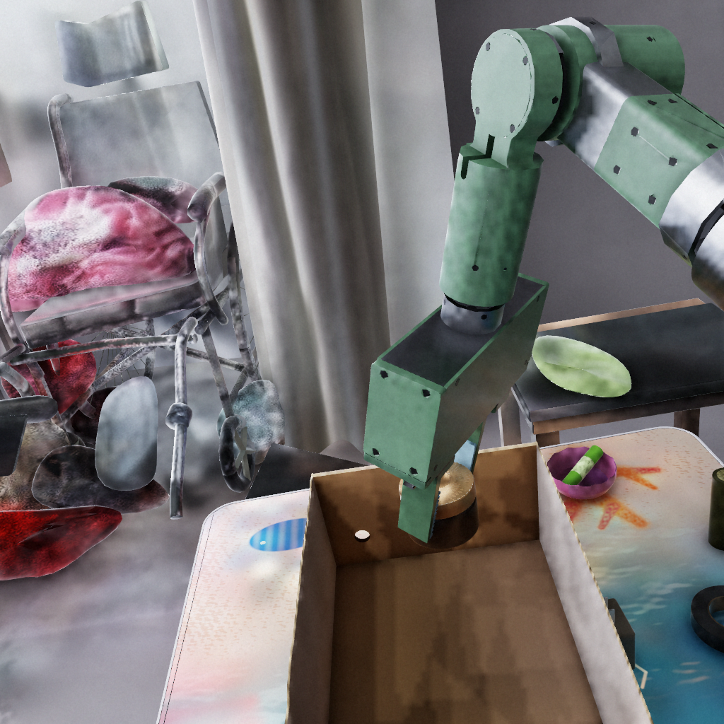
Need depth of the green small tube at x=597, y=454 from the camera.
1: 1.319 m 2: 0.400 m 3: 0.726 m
3
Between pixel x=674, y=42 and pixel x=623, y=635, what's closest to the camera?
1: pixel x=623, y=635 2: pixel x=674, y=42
2
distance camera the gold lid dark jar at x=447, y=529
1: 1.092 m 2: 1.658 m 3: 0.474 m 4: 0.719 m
3
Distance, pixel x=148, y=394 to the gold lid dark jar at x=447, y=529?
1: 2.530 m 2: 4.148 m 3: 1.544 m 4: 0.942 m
4
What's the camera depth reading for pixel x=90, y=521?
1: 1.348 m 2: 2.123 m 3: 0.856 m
1
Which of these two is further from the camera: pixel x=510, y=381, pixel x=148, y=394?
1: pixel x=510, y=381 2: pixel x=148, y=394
2
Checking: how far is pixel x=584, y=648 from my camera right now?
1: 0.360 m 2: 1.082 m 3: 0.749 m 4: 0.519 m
4
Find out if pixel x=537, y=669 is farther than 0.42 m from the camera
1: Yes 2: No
1
